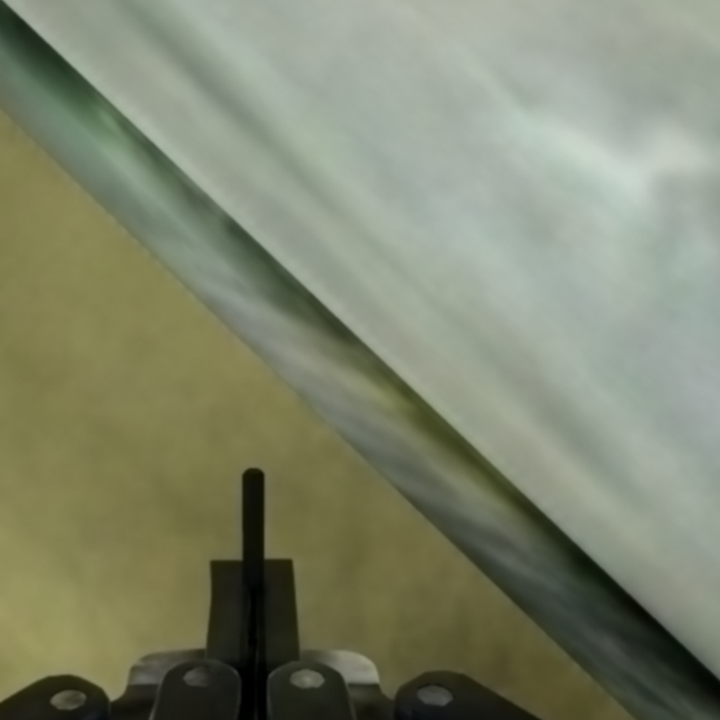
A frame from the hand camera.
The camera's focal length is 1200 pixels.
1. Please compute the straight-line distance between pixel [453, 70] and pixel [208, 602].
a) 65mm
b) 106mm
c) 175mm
c
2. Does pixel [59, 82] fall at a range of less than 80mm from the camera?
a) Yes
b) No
b
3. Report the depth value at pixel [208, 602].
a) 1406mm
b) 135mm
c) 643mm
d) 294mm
d
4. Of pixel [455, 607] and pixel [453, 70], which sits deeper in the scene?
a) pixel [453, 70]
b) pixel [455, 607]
b
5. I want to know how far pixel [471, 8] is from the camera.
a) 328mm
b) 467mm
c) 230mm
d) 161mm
d
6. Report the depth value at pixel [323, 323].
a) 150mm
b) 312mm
a
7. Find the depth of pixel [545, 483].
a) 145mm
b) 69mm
a
